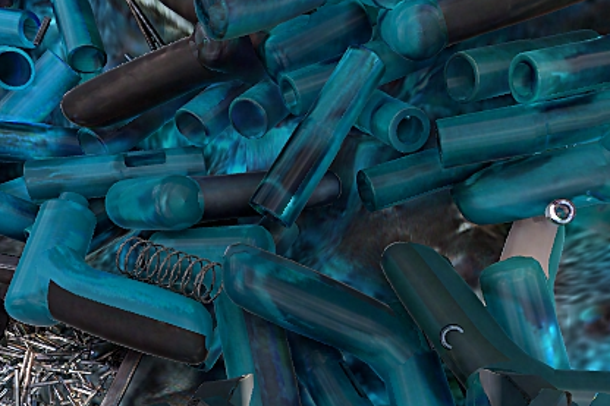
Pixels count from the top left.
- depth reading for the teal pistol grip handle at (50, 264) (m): 0.34
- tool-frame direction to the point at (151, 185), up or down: up
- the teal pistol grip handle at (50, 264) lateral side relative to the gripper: left
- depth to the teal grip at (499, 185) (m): 0.36
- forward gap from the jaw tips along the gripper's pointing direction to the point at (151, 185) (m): 0.12
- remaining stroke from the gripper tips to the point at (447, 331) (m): 0.06
